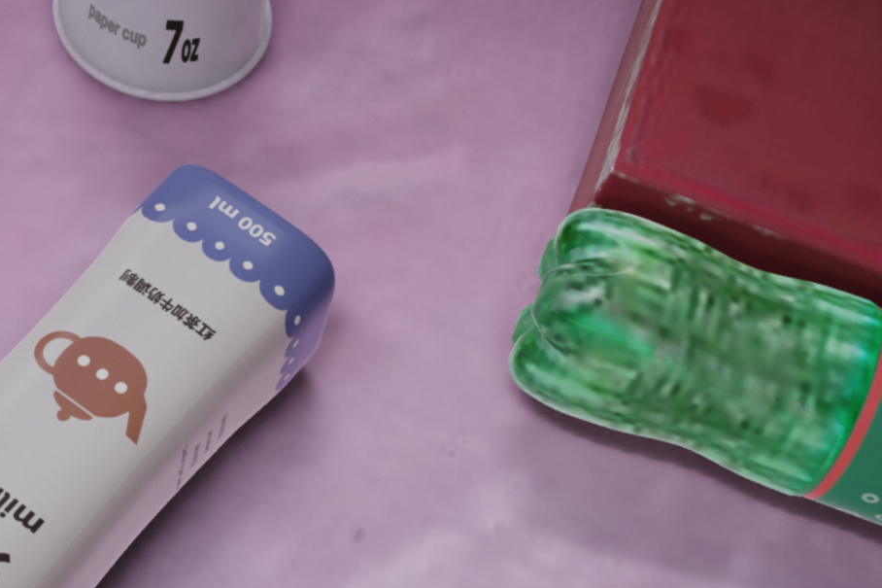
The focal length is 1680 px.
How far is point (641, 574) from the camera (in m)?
0.51
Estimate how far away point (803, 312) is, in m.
0.48
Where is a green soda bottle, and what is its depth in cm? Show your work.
Location: (732, 328)
Edge pixels: (689, 449), (755, 268)
Size in the image = sqrt((755 - 689)^2 + (449 - 268)^2) = 193 px
Real size ≈ 5.6 cm
Depth = focal length * real size / size in the image = 1680 * 5.6 / 193 = 48.7 cm
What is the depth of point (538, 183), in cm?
56.9
